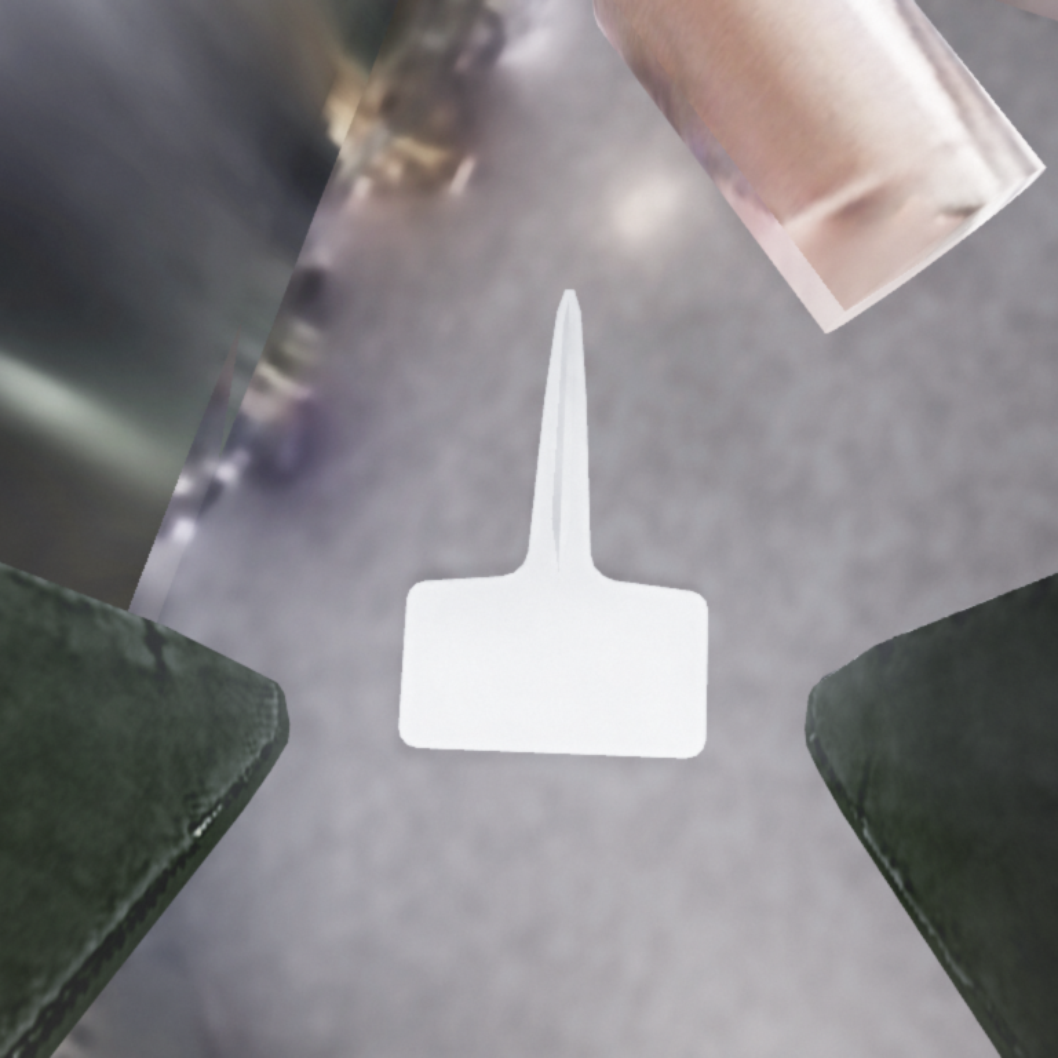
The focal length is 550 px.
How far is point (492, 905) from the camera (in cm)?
11.2
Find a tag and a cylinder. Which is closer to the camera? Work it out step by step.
Tag: at (526, 644), depth ~ 11.4 cm
Cylinder: at (894, 123), depth ~ 8.6 cm
Compare the depths: 8.6 < 11.4
Closer to the camera: cylinder
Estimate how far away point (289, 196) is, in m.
0.119
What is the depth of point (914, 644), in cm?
6.1
